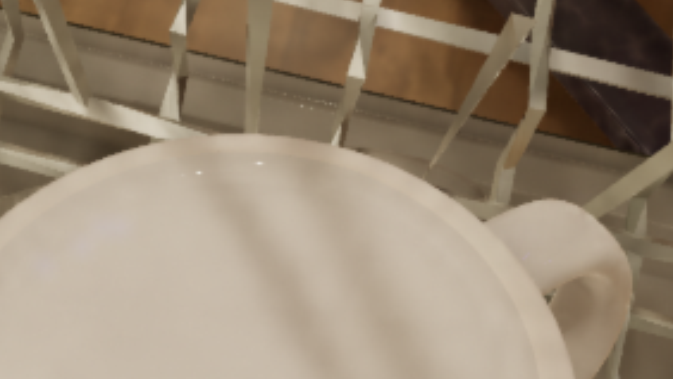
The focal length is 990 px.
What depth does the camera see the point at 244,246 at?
roughly 13.5 cm
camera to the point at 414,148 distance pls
roughly 62.1 cm
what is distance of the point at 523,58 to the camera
roughly 23.3 cm
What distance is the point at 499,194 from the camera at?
roughly 23.8 cm
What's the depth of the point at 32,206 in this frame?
roughly 13.5 cm
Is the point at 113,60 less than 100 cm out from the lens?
yes
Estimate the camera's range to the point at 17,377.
roughly 11.9 cm
